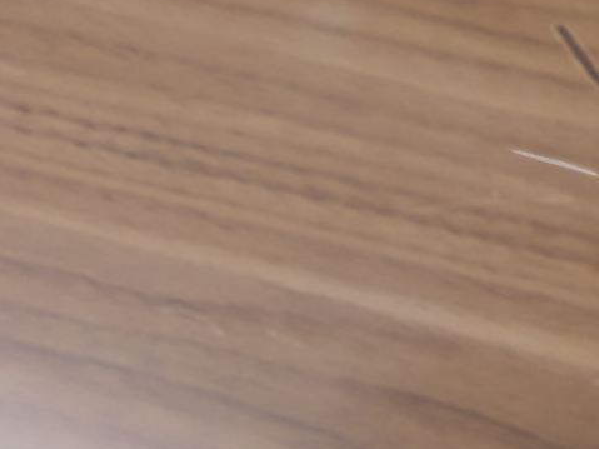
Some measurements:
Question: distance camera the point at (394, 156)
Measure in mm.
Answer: Approximately 271 millimeters

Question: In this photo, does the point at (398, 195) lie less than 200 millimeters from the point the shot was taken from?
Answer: Nope

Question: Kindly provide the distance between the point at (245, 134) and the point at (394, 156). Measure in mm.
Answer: Approximately 32 millimeters

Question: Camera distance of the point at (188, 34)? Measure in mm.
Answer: Approximately 283 millimeters

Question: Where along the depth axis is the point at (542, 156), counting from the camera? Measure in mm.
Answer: Approximately 269 millimeters

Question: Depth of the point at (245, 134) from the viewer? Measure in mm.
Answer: Approximately 275 millimeters

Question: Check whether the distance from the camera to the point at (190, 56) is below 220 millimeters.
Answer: Nope

